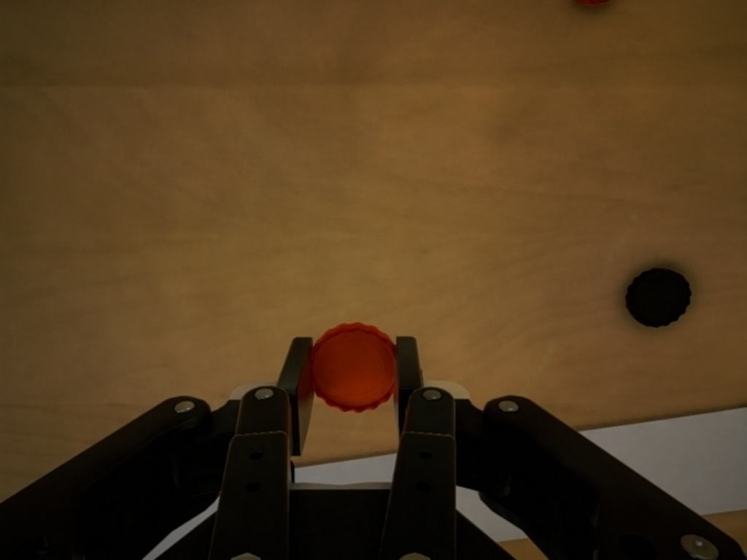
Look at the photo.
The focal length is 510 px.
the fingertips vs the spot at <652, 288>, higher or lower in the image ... Lower
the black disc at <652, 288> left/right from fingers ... Right: 14.9 centimeters
